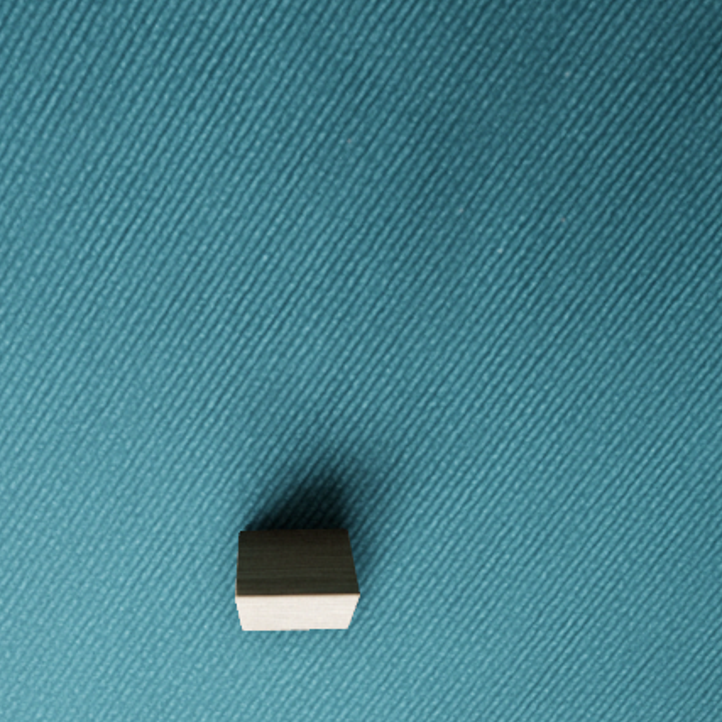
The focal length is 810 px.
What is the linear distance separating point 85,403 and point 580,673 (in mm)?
147

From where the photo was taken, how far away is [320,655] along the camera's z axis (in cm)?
22.4

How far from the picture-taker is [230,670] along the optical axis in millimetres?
222

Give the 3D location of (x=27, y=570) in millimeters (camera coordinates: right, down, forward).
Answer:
(-85, 53, 207)

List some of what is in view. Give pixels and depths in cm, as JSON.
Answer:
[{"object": "plain wood triangle block", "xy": [268, 580], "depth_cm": 19.0}]

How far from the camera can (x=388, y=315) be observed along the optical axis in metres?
0.20

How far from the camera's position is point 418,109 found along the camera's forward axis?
181 millimetres

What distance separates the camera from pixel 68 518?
203mm

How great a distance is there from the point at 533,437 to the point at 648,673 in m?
0.07

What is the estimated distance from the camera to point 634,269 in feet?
0.65

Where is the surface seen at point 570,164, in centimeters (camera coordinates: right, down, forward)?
(4.8, -4.6, 18.9)

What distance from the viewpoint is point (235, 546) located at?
0.21 metres

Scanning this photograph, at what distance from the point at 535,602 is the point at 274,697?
0.07m

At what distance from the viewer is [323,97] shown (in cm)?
17.7

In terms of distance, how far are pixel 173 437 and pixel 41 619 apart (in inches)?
2.41

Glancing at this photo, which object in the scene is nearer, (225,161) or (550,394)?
(225,161)

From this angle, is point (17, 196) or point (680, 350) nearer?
point (17, 196)
